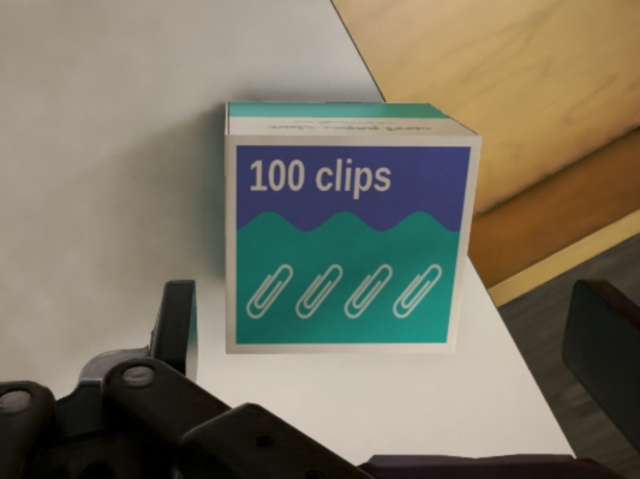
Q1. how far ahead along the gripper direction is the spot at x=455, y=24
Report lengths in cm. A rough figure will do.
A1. 25

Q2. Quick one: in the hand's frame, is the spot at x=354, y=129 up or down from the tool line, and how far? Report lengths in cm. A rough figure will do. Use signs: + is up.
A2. 3

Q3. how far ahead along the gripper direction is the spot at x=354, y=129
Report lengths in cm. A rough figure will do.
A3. 5

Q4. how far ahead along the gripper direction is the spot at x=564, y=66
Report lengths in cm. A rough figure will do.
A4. 25

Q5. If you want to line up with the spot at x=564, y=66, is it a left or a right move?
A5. right

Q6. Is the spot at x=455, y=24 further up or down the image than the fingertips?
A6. up

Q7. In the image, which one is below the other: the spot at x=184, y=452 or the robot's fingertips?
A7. the spot at x=184, y=452

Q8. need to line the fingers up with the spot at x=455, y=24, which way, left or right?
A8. right

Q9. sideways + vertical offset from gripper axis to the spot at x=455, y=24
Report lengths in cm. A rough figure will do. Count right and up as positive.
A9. (9, 5)

